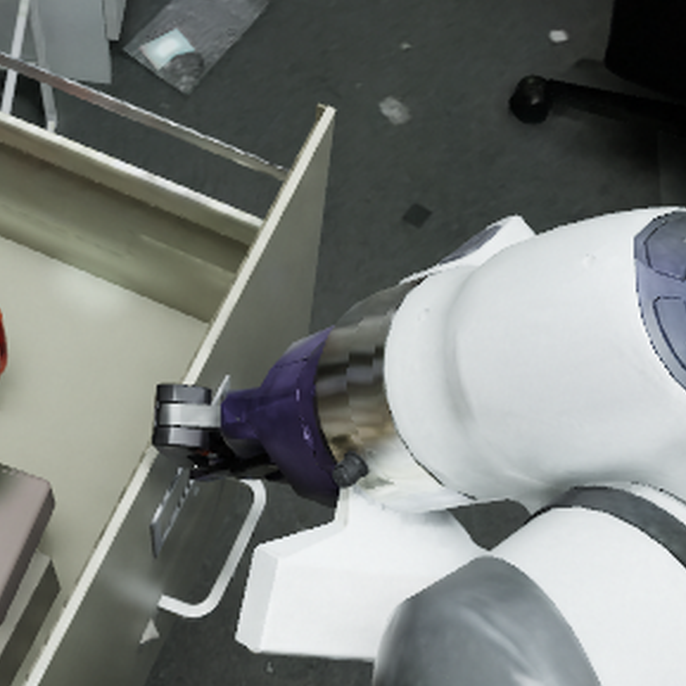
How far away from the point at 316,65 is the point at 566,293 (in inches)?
76.97

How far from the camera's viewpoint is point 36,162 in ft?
3.203

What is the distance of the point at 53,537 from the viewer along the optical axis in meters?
1.012

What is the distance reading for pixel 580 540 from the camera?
1.673ft

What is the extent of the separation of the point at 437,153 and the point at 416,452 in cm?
182.0

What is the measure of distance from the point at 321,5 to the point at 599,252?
2.021 metres

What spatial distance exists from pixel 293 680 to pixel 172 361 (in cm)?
103.7

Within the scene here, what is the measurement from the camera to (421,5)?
2.466 meters

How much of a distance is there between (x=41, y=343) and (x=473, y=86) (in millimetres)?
1454

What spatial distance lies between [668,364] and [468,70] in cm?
199.6

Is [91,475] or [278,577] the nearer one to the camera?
[278,577]

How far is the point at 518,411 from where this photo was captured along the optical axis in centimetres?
51.6

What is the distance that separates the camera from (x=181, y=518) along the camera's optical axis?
0.870 m

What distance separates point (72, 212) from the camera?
3.336ft

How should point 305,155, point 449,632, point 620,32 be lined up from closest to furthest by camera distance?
point 449,632, point 305,155, point 620,32

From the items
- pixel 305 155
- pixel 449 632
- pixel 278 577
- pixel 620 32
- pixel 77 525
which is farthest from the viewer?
pixel 620 32

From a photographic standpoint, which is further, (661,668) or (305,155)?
(305,155)

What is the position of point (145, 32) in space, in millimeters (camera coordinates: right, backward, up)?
(-295, -2402, 466)

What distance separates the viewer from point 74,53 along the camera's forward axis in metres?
2.302

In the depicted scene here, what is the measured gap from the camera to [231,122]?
7.720ft

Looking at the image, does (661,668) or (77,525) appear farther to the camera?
(77,525)

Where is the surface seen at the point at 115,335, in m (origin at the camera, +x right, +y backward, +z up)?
(-0.151, -1.072, 0.005)

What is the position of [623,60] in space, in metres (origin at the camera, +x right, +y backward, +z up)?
(0.333, -1.894, 0.336)
